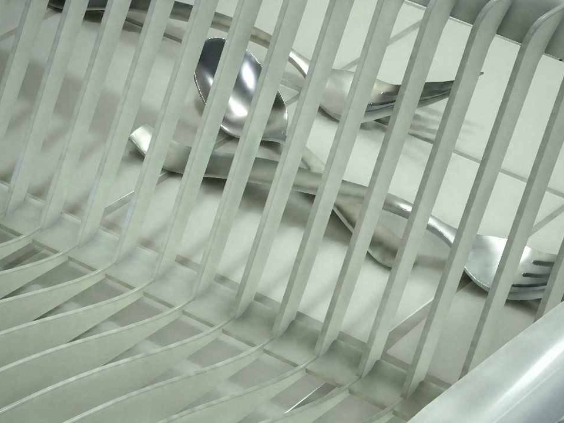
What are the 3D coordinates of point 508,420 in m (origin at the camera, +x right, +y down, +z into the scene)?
(0.044, 0.041, 0.420)

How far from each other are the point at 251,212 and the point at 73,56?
0.123 metres

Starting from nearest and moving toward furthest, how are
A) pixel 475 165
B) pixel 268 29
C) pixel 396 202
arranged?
1. pixel 396 202
2. pixel 475 165
3. pixel 268 29

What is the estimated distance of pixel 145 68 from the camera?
2.086 feet

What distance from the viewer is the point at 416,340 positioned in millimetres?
638

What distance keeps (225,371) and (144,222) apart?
111mm

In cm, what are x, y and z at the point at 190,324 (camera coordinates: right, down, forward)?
(-2.8, 3.4, 64.2)

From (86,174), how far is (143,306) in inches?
3.12

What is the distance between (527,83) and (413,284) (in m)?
0.110

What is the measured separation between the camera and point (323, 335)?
59.4cm

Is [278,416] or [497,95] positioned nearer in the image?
[278,416]

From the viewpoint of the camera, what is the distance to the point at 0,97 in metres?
0.658

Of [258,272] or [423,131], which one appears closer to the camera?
[258,272]

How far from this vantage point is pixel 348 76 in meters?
0.764

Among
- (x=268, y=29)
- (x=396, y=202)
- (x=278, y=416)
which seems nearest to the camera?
(x=278, y=416)

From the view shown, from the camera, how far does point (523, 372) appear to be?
0.432 m

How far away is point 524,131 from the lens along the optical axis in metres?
0.744

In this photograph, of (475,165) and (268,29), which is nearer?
(475,165)

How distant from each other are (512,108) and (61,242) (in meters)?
0.152

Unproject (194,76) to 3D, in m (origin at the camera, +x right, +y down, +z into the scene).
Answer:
(-0.030, -0.047, 0.742)

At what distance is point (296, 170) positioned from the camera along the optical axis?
60.9cm

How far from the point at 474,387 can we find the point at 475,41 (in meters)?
0.168

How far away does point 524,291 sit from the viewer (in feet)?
2.140
